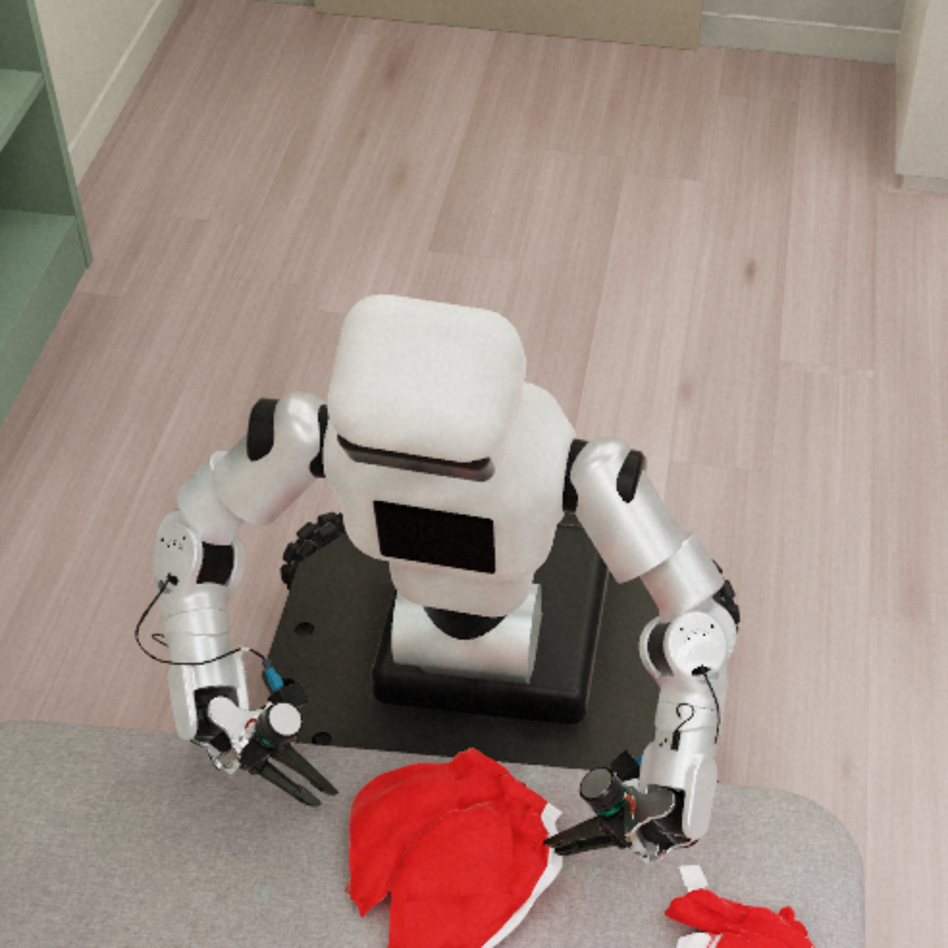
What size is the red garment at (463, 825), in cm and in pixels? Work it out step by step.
Real size ≈ 21.8 cm
Edges: (389, 918), (508, 771)
Size in the image = √((508 − 389)² + (918 − 771)²) = 189 px
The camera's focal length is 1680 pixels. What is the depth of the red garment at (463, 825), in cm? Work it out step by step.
Distance = focal length × real size / size in the image = 1680 × 21.8 / 189 = 193.8 cm
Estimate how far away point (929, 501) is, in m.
2.915
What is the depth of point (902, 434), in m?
3.029
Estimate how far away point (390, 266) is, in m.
3.289
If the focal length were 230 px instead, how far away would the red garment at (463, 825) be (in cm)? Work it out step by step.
Distance = focal length × real size / size in the image = 230 × 21.8 / 189 = 26.5 cm
